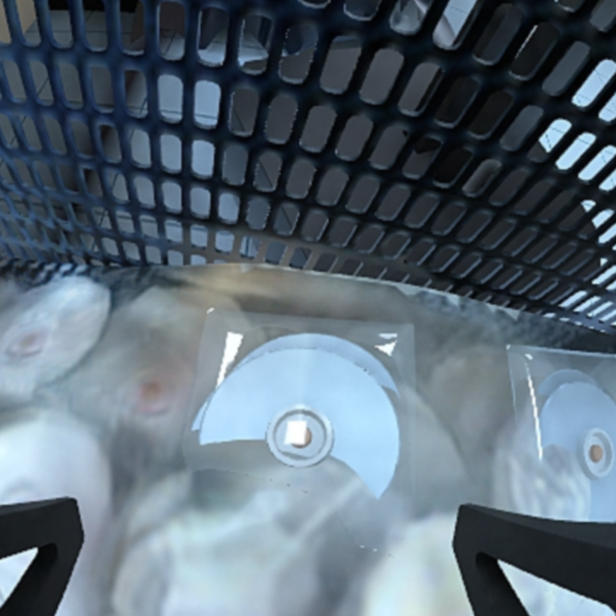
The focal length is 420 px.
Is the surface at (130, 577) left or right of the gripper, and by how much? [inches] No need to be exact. The lateral offset of the surface at (130, 577) from the gripper fingertips is 2 in left.
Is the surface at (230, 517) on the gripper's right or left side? Relative to my fingers, the surface at (230, 517) is on my left.
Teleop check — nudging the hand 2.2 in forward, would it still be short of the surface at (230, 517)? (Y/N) N.
